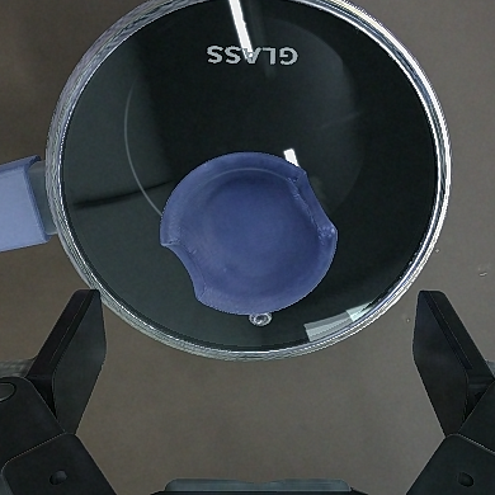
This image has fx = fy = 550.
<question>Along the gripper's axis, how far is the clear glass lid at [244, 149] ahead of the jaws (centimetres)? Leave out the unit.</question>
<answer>6.1</answer>
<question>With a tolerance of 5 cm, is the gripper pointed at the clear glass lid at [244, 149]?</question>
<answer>yes</answer>
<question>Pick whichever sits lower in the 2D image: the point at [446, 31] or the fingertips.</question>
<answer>the fingertips</answer>
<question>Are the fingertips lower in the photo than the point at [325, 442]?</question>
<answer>no</answer>
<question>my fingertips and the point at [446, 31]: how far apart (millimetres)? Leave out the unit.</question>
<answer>205</answer>
